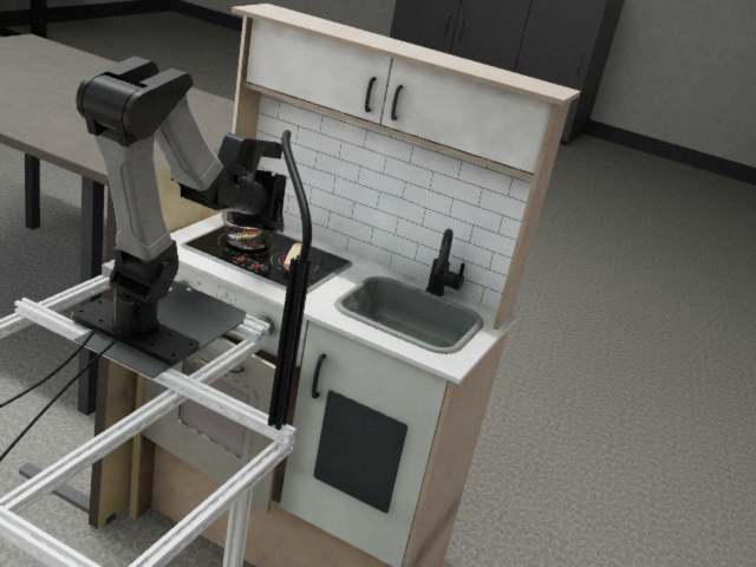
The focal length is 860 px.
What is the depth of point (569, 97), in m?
1.367
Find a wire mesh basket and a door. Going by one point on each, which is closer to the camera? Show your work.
Wire mesh basket: pixel (246, 246), depth ~ 166.2 cm
Door: pixel (372, 432), depth ~ 150.8 cm
Depths: 150.8 < 166.2
Closer: door
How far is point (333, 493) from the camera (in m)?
1.603
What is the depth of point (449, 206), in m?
1.597
